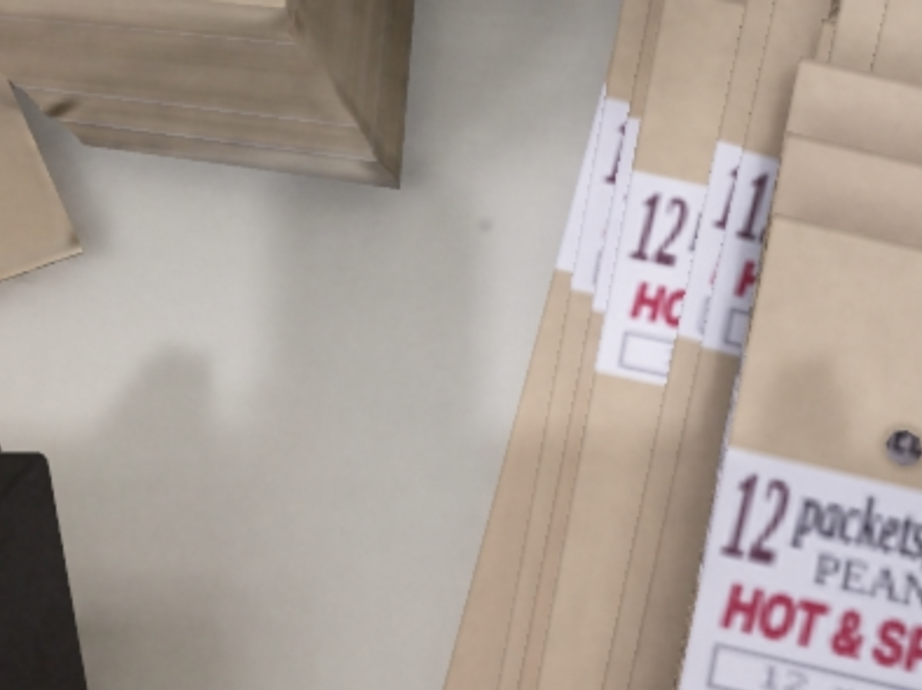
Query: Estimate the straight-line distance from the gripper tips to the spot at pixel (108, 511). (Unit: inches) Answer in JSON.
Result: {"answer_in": 4.1}
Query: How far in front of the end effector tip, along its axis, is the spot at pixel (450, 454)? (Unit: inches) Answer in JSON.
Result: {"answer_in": 3.4}
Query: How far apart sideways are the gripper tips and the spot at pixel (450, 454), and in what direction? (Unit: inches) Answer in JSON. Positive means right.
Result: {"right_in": -0.7}
